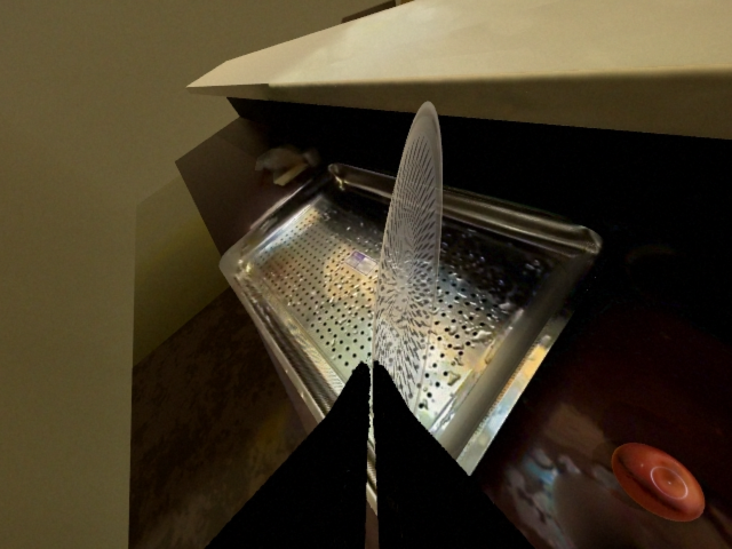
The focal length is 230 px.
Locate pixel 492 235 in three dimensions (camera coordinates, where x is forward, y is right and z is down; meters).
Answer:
(0.359, 0.199, -0.062)

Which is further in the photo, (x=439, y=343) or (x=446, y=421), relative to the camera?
(x=439, y=343)

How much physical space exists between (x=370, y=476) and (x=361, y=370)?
0.697 ft

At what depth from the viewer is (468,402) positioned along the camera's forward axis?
0.837ft

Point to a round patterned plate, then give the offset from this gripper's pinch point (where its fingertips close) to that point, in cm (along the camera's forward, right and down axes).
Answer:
[407, 363], offset (12.5, 3.8, 4.4)

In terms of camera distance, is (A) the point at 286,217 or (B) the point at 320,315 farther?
(A) the point at 286,217

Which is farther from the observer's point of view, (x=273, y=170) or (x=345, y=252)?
(x=273, y=170)

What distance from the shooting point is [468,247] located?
364 mm

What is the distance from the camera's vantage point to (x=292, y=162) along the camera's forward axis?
2.487 feet

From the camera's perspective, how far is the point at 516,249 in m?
0.335

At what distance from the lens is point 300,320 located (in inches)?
15.66

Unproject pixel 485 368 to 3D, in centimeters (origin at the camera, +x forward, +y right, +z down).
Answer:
(26.7, 14.0, 11.1)

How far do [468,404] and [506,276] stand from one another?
0.177 meters

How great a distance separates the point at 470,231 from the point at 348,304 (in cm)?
23.8

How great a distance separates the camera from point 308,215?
57.1 centimetres

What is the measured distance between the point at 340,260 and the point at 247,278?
20.7 centimetres

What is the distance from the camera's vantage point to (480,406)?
0.817 feet

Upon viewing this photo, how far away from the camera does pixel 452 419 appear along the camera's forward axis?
0.825 ft
